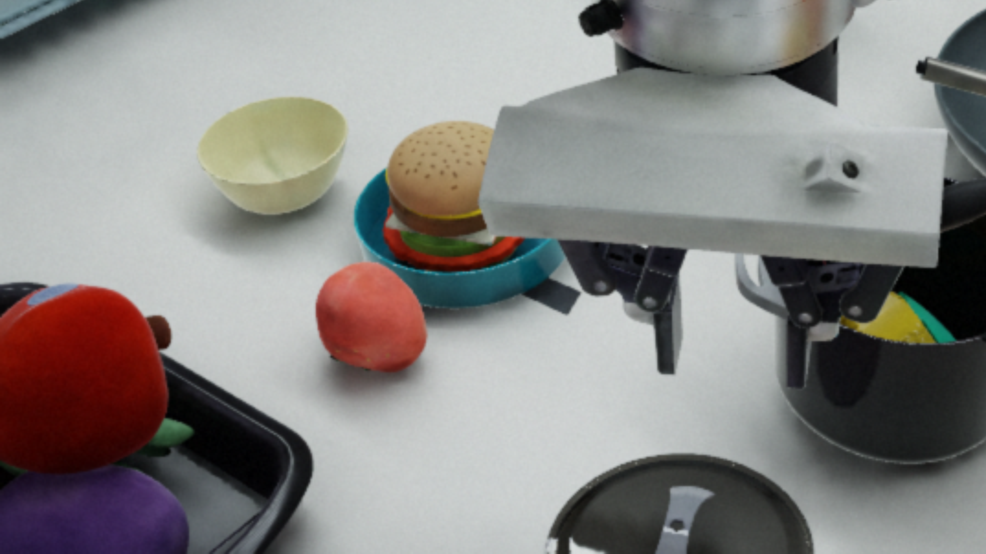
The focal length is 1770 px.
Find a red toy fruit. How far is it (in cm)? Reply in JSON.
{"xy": [386, 336], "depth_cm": 82.6}
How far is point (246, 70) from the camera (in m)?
1.088
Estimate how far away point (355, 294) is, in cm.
82.3
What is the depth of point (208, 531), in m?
0.773
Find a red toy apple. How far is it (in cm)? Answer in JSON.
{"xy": [92, 349], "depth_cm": 71.5}
